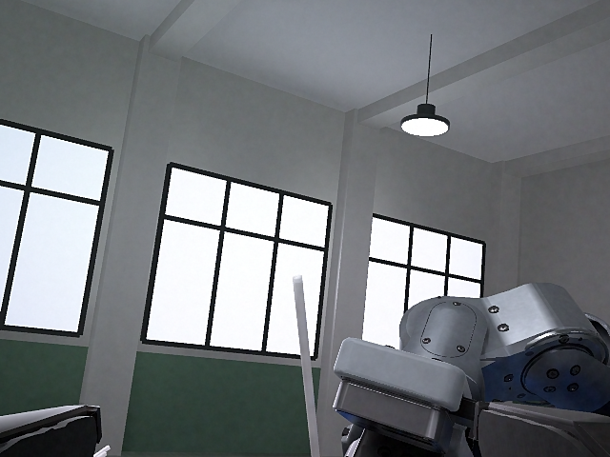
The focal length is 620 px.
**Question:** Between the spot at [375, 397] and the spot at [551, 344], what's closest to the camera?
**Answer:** the spot at [375, 397]

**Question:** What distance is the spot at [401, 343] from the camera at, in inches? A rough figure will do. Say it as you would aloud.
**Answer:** thirteen inches

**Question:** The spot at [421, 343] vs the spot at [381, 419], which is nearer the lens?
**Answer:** the spot at [381, 419]

